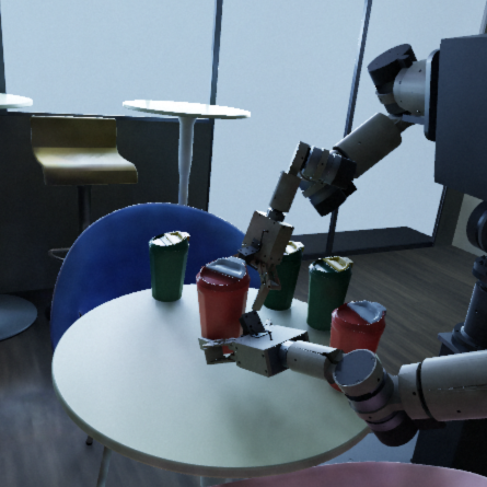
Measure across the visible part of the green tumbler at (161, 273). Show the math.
Physical span ≈ 7.5 cm
Edge pixels: (149, 273), (184, 274)
Apparent span = √((184 - 149)² + (274 - 273)²) = 35 px
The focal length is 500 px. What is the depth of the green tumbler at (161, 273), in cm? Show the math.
Depth = focal length · physical span / apparent span = 500 · 7.5 / 35 = 107.1 cm
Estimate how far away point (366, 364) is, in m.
0.589
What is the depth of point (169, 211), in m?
1.488
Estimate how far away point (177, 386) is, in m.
0.826
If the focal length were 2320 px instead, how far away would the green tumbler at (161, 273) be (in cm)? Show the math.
Depth = focal length · physical span / apparent span = 2320 · 7.5 / 35 = 497.1 cm
